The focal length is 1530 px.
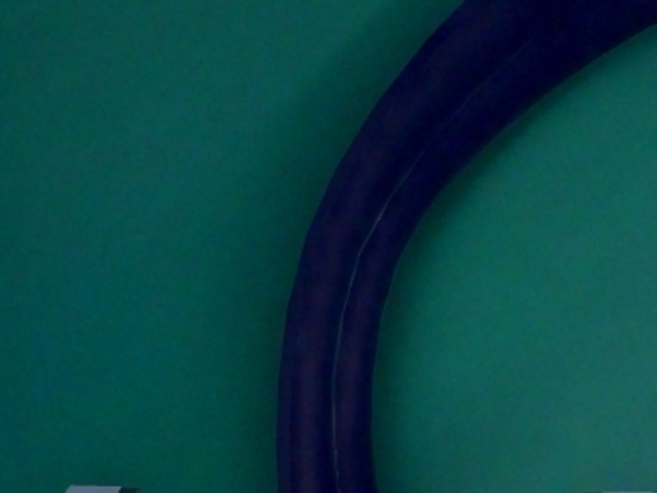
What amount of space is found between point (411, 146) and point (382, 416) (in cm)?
3.6

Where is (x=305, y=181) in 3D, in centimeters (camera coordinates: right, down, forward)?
(-0.3, -0.8, 18.9)

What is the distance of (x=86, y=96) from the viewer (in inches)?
7.42

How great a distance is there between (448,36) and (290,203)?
0.104ft

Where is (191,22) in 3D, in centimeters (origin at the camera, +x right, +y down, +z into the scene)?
(-1.7, -2.7, 18.8)

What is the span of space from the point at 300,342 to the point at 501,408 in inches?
1.23

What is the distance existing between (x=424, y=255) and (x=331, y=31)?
3.0 cm

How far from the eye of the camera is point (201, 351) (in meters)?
0.190

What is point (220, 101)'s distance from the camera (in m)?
0.188

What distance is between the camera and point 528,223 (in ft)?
0.619

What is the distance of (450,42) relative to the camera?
0.170 m

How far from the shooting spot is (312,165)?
0.618ft

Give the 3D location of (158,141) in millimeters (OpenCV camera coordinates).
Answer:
(-21, -13, 189)

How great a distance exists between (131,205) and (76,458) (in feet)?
0.105

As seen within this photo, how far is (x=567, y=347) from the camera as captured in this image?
18.9cm

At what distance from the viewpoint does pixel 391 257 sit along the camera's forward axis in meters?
0.181

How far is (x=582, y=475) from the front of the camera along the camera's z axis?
19.0 cm

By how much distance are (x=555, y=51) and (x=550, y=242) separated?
0.080 ft
